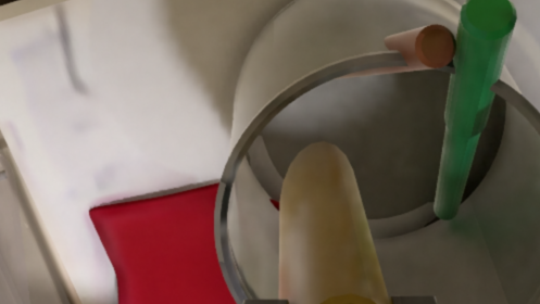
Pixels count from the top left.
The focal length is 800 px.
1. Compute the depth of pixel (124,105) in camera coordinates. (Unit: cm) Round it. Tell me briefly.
The image puts pixel (124,105) at a depth of 27 cm.
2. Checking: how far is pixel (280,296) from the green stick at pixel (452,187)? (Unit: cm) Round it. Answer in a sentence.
A straight line from pixel (280,296) to the green stick at pixel (452,187) would be 12 cm long.
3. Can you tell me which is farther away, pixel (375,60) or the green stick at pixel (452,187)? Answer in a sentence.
Of pixel (375,60) and the green stick at pixel (452,187), the more remote from the camera is the green stick at pixel (452,187).
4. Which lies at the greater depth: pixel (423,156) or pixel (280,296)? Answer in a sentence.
Between pixel (423,156) and pixel (280,296), the more distant from the lens is pixel (423,156).
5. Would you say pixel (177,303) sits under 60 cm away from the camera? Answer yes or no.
Yes.
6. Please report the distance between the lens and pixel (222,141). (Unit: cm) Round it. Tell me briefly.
The z-distance from the camera to pixel (222,141) is 28 cm.
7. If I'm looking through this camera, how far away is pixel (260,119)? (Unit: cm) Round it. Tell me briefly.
In camera coordinates, pixel (260,119) has a depth of 18 cm.
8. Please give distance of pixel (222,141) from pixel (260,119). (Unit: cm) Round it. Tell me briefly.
Between pixel (222,141) and pixel (260,119), the distance is 10 cm.
